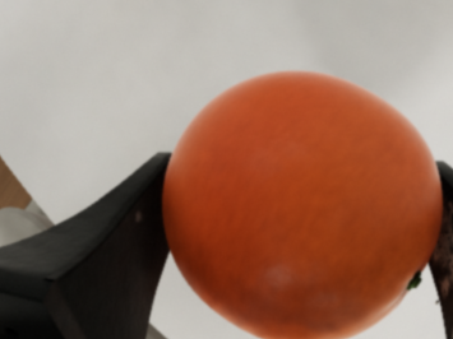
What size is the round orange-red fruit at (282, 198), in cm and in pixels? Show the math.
Real size ≈ 6.5 cm
Endpoints: (176, 145), (423, 269)
Size in the image = √((423 - 176)² + (269 - 145)²) = 276 px
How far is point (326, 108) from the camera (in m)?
0.09
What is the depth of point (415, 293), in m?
0.22
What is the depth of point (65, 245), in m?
0.07
